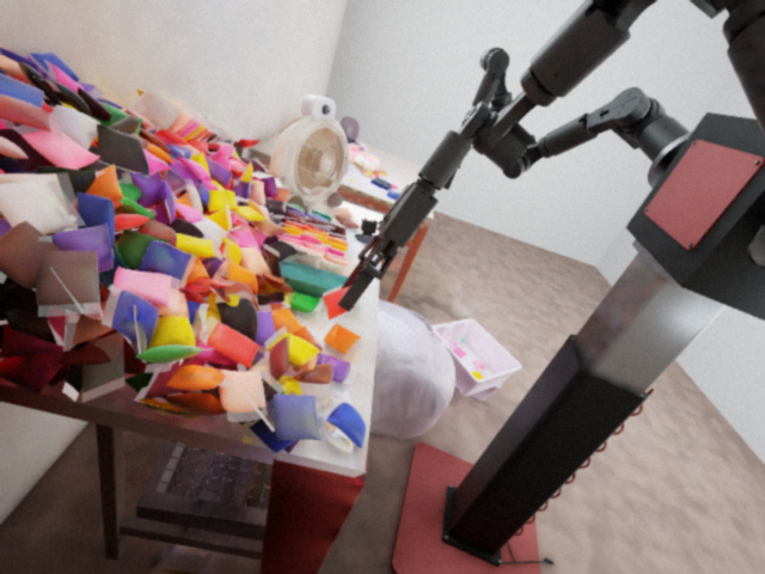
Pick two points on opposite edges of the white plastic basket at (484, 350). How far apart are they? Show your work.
Real span ≈ 34.3 cm
Edge pixels: (464, 319), (493, 387)
Span in the image = √((493 - 464)² + (387 - 319)²) = 74 px
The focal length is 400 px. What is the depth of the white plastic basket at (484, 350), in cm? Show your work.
Depth = focal length × real span / span in the image = 400 × 34.3 / 74 = 185.4 cm
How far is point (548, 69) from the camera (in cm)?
52.3
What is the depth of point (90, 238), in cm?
41.2
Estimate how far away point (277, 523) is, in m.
0.575
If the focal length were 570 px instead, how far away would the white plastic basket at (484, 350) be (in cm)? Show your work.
Depth = focal length × real span / span in the image = 570 × 34.3 / 74 = 264.2 cm
